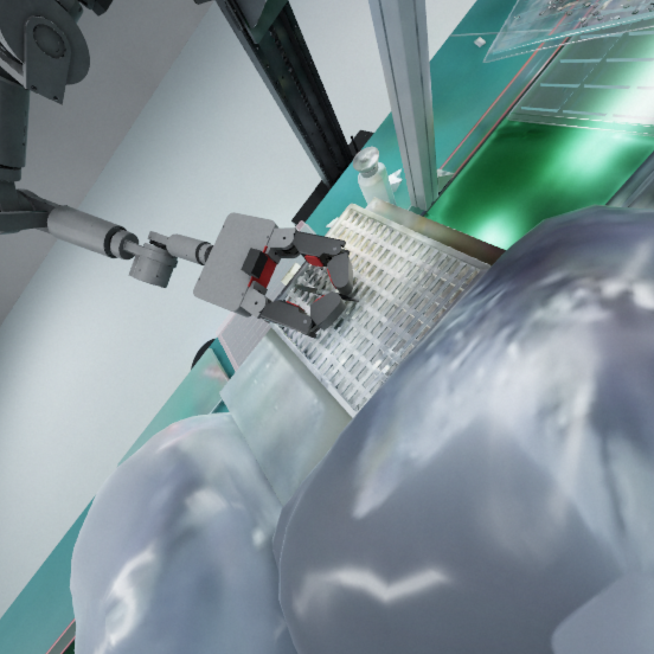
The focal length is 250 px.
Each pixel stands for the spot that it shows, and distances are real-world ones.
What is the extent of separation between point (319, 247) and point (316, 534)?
0.367m

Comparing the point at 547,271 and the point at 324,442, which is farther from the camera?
the point at 324,442

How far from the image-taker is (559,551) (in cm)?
15.9

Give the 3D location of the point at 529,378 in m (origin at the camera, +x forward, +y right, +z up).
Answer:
(0.207, 0.164, -0.042)

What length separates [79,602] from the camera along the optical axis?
1.216ft

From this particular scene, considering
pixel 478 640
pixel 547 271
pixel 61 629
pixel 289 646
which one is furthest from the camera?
pixel 61 629

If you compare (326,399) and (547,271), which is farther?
(326,399)

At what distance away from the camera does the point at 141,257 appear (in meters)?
0.494

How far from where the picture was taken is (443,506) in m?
0.201

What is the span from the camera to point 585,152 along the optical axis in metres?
0.426

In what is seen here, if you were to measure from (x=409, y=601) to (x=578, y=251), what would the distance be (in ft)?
1.075

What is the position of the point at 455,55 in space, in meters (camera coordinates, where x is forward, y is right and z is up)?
(0.598, 0.311, 0.664)

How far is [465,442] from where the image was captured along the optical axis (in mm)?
213

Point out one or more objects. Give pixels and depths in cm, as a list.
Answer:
- silver cap (364, 159): 44.4 cm
- metal post (398, 1): 24.0 cm

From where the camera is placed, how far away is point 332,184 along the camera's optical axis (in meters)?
0.984

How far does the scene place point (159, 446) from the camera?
0.454 metres

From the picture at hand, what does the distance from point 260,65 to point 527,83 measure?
24.62 inches

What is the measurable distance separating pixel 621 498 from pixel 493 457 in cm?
6.3
